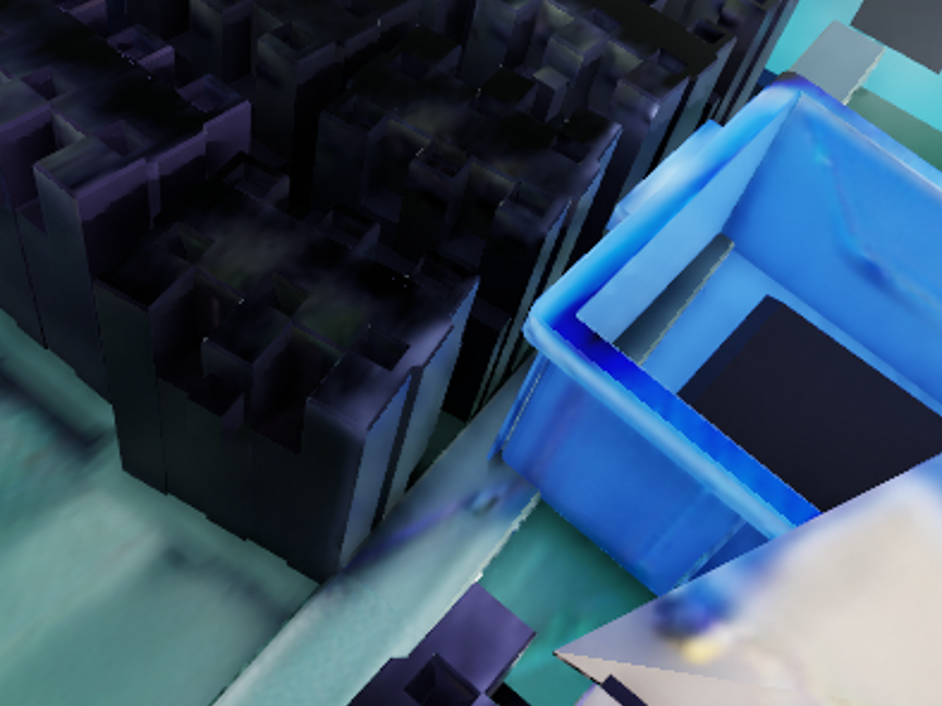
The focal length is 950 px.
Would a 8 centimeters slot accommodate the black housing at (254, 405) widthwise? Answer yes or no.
No.
